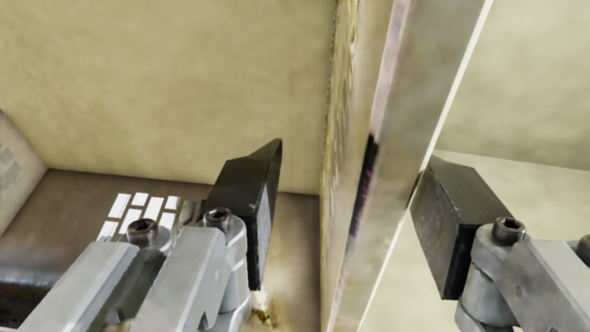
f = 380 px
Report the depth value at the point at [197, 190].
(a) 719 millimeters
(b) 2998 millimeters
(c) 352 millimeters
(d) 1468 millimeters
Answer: c
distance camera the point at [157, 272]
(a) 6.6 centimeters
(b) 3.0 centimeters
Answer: a
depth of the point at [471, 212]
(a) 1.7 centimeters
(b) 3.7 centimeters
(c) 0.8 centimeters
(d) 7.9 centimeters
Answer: d
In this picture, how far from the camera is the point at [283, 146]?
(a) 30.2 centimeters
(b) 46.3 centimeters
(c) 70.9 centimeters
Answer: a
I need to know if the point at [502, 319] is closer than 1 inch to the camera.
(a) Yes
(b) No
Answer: b
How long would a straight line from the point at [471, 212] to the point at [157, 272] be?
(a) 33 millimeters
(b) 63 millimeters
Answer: b
